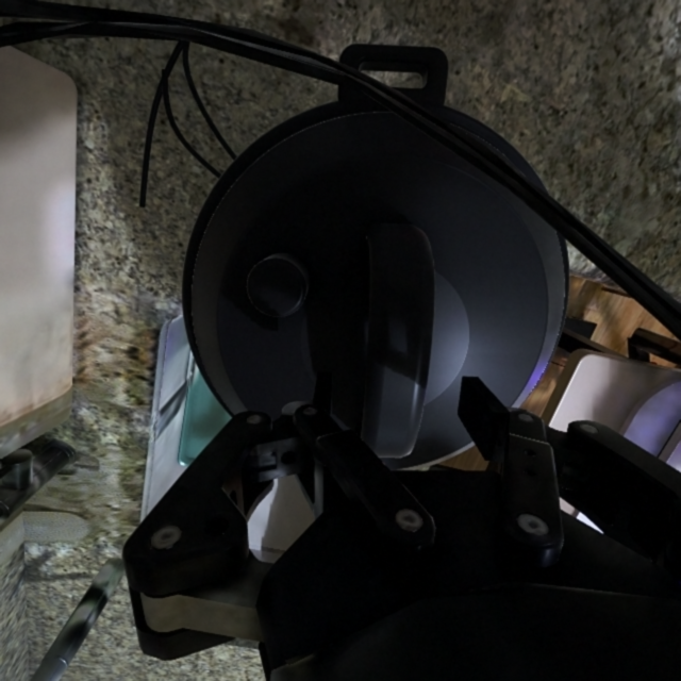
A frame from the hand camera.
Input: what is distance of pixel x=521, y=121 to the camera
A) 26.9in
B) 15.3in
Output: B)
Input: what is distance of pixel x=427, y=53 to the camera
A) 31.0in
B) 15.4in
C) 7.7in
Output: C)
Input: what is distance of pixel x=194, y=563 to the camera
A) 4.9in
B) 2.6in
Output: B)
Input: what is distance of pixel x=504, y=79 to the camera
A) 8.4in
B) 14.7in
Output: B)
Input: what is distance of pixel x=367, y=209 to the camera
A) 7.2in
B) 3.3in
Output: A)
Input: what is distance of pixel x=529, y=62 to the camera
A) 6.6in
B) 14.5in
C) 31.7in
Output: B)
